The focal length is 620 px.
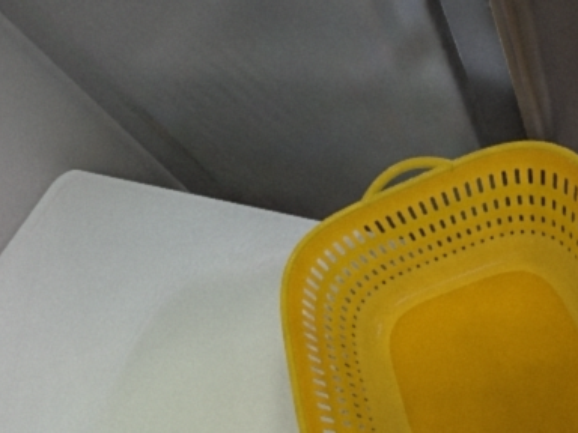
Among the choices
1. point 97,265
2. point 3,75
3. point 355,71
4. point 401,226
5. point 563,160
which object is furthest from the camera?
point 3,75

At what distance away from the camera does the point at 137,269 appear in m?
0.582

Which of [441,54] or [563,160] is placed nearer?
[563,160]

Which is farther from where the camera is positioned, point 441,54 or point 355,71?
point 355,71

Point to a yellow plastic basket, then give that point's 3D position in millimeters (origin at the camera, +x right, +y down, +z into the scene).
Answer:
(447, 331), at (105, 76, 407)

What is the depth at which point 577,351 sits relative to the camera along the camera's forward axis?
36.4 centimetres

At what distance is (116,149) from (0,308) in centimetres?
25.9

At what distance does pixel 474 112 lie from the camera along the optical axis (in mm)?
429

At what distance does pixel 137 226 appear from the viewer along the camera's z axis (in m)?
0.618

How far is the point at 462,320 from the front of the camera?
0.407 metres

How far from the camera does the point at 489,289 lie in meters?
0.410

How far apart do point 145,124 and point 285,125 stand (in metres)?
0.232

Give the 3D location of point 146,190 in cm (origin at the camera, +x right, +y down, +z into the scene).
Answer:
(-14.9, -2.8, 64.5)

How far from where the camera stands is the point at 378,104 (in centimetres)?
46.2

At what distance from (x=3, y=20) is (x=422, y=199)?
52.2 cm

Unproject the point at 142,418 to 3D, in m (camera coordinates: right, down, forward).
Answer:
(-0.115, 0.159, 0.483)

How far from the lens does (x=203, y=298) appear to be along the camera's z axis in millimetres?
524

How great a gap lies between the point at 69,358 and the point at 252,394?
201 mm
